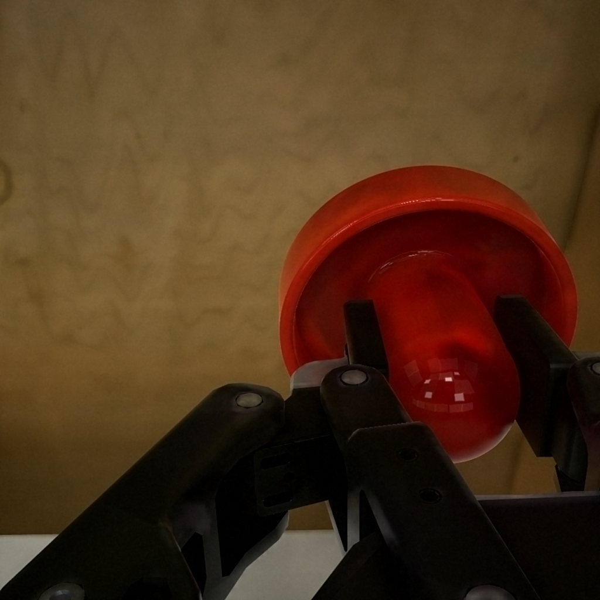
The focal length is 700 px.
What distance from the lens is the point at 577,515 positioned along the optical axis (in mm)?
94

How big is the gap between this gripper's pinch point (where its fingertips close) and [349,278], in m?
0.026

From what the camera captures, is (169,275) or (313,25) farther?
(169,275)

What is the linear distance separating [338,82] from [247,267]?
100 millimetres

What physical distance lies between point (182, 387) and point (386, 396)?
28.5cm

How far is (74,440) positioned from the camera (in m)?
0.418

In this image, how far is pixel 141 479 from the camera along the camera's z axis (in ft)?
0.326

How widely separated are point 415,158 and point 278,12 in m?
0.084

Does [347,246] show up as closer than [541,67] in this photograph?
Yes

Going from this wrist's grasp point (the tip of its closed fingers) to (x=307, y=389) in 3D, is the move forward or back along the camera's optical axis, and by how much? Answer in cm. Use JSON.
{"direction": "back", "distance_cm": 3.8}

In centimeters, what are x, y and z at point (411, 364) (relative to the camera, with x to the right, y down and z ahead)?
(2.3, 1.3, 14.5)

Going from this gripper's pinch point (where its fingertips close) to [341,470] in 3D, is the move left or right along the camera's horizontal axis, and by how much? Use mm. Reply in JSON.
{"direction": "left", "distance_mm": 25}

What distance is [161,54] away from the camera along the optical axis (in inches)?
10.86

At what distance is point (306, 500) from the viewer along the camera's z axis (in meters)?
0.123

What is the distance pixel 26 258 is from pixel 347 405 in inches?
10.39

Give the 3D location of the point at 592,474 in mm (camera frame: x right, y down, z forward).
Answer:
(45, 27, 107)

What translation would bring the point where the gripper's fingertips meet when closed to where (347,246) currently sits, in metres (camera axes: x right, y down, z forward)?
(-0.020, -0.021, 0.006)

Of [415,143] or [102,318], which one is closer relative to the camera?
[415,143]

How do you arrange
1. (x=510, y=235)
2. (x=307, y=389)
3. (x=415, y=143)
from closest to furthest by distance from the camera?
(x=307, y=389), (x=510, y=235), (x=415, y=143)

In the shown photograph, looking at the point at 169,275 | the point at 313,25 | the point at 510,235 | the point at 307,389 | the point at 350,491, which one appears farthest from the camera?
the point at 169,275

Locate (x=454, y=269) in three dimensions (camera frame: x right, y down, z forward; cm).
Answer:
(3.9, -0.8, 17.7)

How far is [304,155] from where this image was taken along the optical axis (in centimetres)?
30.2

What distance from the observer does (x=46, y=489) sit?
448mm

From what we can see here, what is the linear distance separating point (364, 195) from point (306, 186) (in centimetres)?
14.9

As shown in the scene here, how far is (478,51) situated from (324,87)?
0.061 meters

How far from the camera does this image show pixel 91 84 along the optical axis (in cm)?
28.4

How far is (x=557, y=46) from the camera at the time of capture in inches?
10.73
